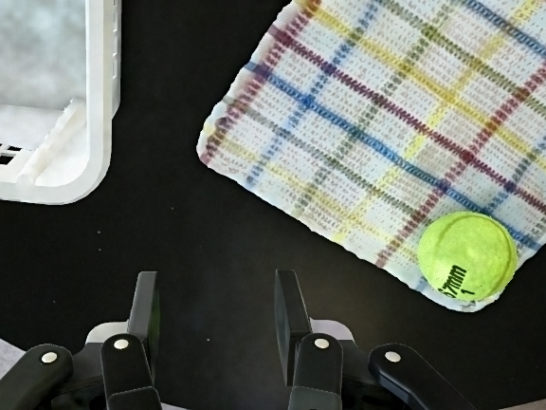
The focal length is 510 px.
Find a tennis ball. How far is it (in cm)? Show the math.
Position in the image: (450, 244)
Opposite edges: (445, 295), (490, 216)
Size in pixels = sqrt((490 - 445)^2 + (295 - 216)^2) = 91 px
Actual size ≈ 6.6 cm
Distance from the camera = focal length * actual size / size in pixels = 510 * 6.6 / 91 = 37.0 cm
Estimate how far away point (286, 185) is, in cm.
40.1
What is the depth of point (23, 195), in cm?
29.4
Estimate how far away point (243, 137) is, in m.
0.388
